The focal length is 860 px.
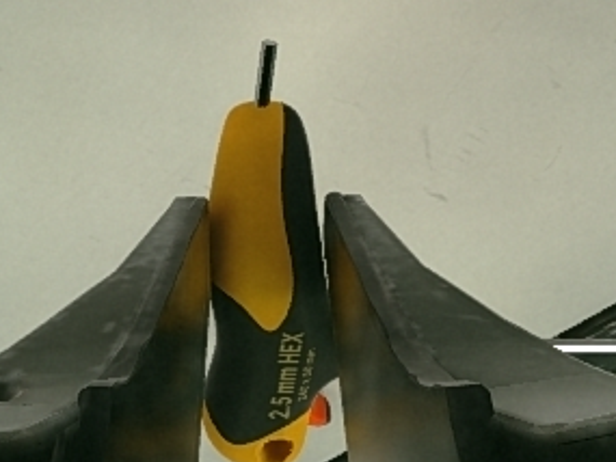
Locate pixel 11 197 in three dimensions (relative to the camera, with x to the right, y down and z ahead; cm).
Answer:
(-10.4, -1.2, 29.9)

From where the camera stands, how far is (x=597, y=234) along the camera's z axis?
13.65 inches

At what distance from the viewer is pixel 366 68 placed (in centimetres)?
26.2

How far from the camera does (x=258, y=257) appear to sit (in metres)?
0.142

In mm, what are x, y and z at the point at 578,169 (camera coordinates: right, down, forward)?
(98, -23, 312)

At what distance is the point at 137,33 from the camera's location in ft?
0.798

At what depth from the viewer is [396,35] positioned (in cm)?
25.2

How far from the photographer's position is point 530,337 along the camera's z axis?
0.088 metres

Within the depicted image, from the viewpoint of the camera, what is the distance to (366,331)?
0.339 ft

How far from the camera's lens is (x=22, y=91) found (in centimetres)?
25.8

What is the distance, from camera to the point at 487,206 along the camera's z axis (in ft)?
1.067

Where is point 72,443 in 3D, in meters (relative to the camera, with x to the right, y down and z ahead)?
(-0.018, 0.016, 0.067)
